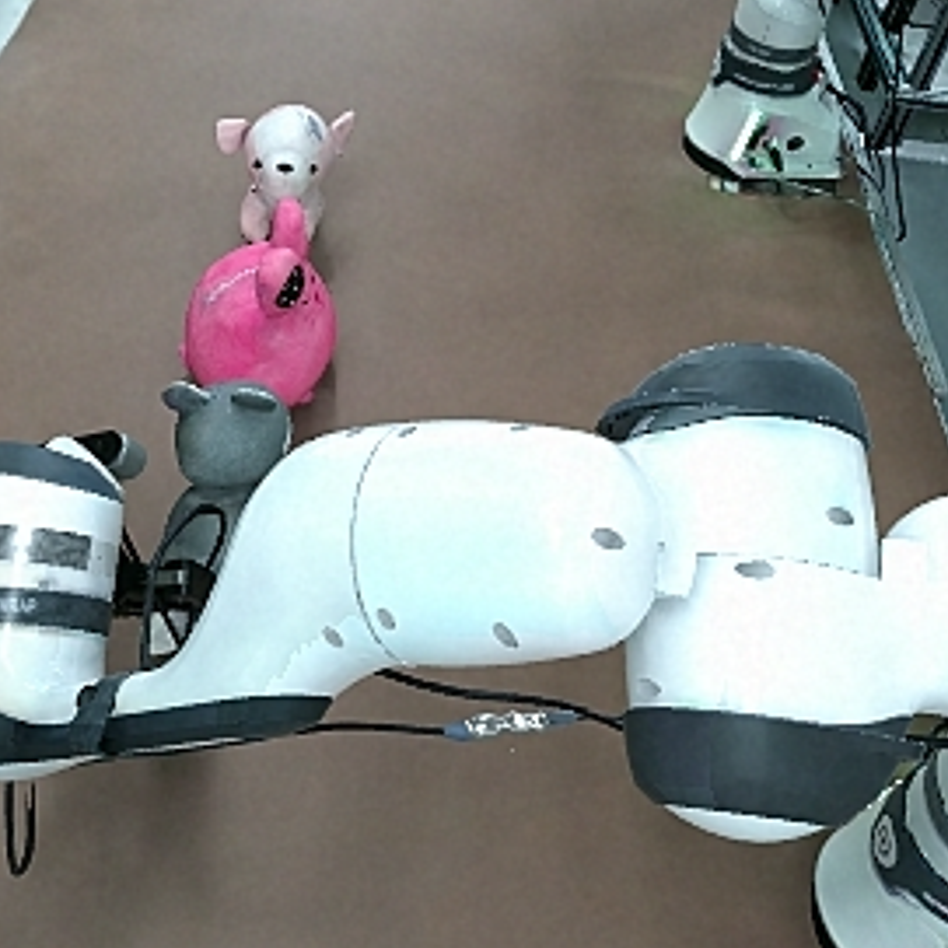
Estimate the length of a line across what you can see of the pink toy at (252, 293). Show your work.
Real span ≈ 14.3 cm
Opposite edges: (199, 280), (335, 314)
Apparent span = √((335 - 199)² + (314 - 280)²) = 140 px
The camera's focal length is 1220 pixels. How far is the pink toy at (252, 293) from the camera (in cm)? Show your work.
Depth = focal length · real span / apparent span = 1220 · 14.3 / 140 = 124.6 cm
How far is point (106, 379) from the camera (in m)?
1.298
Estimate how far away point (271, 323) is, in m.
1.204
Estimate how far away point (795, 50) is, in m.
1.540
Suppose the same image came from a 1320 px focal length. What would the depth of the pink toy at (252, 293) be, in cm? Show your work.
Depth = focal length · real span / apparent span = 1320 · 14.3 / 140 = 134.8 cm
